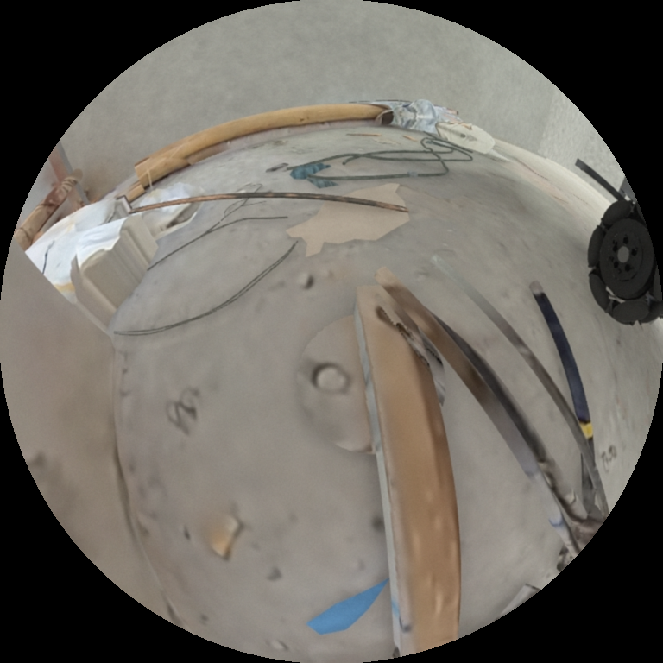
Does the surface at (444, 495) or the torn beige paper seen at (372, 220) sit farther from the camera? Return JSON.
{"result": "torn beige paper seen at (372, 220)"}

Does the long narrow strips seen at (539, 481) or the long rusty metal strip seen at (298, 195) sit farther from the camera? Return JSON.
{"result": "long rusty metal strip"}

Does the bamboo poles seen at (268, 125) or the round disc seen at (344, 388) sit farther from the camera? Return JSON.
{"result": "bamboo poles"}

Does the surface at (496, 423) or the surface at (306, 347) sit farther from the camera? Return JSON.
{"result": "surface at (306, 347)"}

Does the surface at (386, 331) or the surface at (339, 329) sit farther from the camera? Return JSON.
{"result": "surface at (339, 329)"}

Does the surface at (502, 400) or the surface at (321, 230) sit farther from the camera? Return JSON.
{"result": "surface at (321, 230)"}

